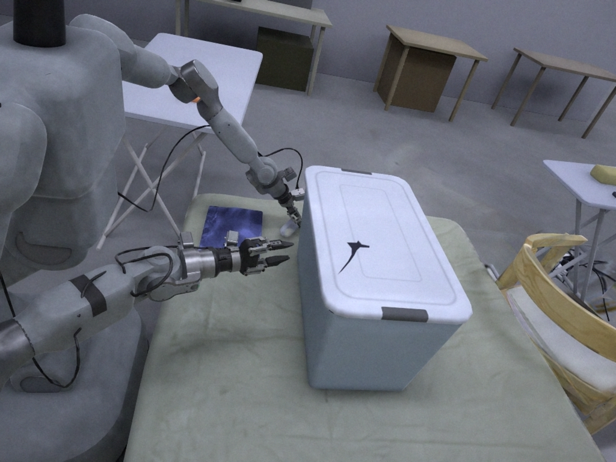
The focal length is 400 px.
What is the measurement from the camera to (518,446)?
3.429 ft

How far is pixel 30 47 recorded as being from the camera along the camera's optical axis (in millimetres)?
631

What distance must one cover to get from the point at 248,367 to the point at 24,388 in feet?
2.00

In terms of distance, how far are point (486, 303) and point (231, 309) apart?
918mm

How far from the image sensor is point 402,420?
104.1 centimetres

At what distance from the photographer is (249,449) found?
2.993ft

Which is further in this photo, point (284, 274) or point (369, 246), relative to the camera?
point (284, 274)

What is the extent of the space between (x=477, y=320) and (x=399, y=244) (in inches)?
21.96

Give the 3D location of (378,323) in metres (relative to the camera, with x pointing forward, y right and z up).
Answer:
(0.875, 0.153, -0.201)

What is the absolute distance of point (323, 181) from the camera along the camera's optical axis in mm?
1215

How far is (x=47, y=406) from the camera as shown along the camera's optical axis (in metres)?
1.08

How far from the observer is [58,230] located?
77.5 centimetres

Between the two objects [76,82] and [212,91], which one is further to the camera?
[212,91]

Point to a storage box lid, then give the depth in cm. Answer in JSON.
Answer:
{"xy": [396, 262], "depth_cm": 97.9}

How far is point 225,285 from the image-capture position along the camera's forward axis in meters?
1.28

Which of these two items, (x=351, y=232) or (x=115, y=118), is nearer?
(x=115, y=118)

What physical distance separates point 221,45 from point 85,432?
2.17m

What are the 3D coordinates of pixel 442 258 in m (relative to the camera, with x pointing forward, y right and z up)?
(1.028, 0.344, -0.072)
